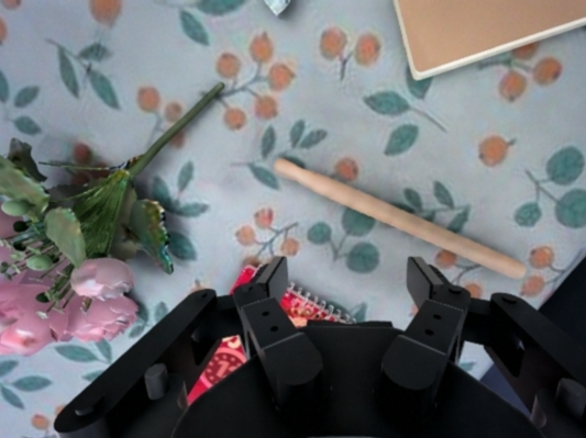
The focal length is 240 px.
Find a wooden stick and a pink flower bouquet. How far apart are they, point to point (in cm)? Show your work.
Wooden stick: pixel (416, 225), depth: about 19.9 cm
Pink flower bouquet: pixel (50, 306), depth: about 18.1 cm
Offset across the image: about 29.4 cm
Depth offset = 19.9 - 18.1 = 1.8 cm
Straight-line distance = sqrt(offset across the image^2 + depth offset^2) = sqrt(29.4^2 + 1.8^2) = 29.5 cm
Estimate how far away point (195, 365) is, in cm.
8.8
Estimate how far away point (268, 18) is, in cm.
19.5
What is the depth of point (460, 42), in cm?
18.2
